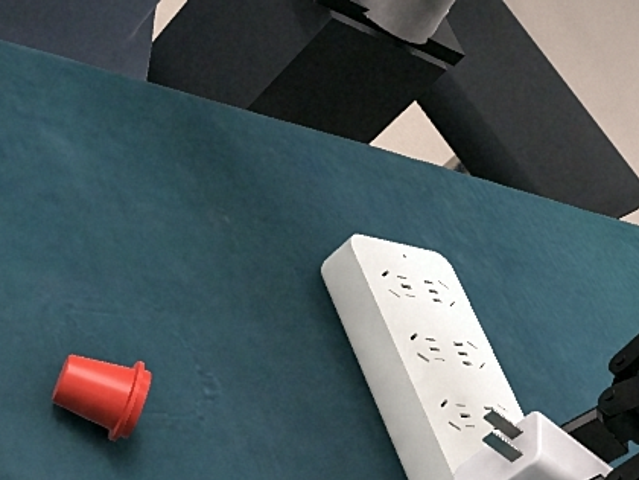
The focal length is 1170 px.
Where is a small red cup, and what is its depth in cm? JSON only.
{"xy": [79, 380], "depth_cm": 46.0}
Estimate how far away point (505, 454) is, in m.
0.450
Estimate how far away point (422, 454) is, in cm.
59.9
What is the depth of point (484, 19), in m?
1.757
